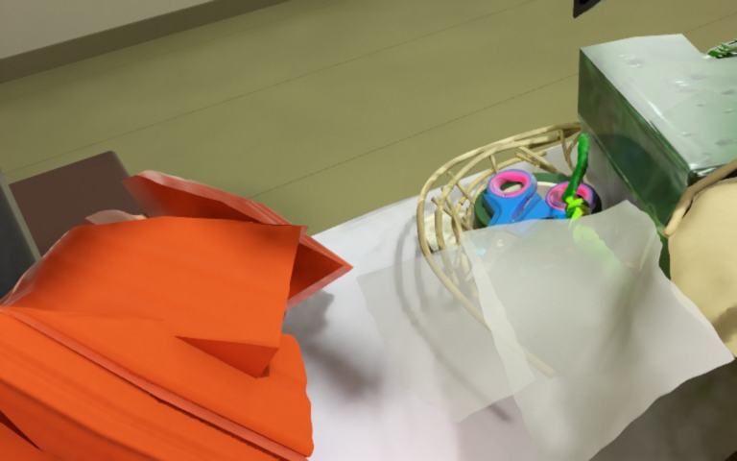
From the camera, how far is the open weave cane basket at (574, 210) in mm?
Approximately 428 mm
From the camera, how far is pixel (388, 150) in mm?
Approximately 1860 mm
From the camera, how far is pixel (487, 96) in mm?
Approximately 2047 mm
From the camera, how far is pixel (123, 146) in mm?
Approximately 2083 mm
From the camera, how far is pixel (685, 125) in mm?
Approximately 380 mm
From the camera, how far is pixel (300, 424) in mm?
Approximately 333 mm
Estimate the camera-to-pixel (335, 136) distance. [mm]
Approximately 1961 mm
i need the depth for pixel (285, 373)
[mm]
Approximately 342 mm
